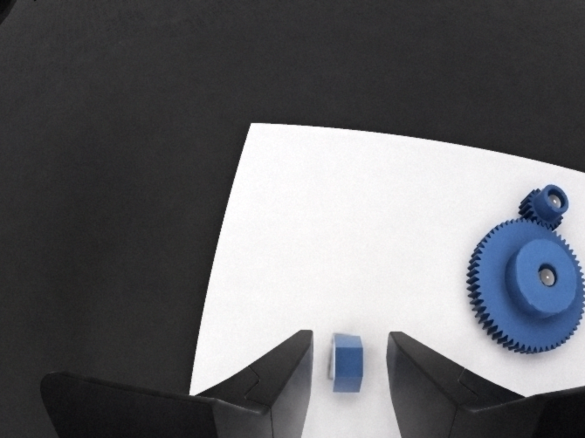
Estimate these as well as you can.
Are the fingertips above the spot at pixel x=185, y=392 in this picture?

yes

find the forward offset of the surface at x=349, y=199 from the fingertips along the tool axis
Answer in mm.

around 62 millimetres

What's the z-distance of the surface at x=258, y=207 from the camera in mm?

around 156 millimetres

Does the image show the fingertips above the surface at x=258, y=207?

no

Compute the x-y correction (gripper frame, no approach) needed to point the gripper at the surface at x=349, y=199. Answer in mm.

right by 2 millimetres, up by 41 millimetres

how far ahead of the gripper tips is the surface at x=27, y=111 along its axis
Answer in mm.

around 122 millimetres

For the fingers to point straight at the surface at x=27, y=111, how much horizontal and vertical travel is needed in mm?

left by 266 millimetres, up by 124 millimetres

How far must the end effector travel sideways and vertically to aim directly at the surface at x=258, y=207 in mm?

left by 40 millimetres, up by 38 millimetres

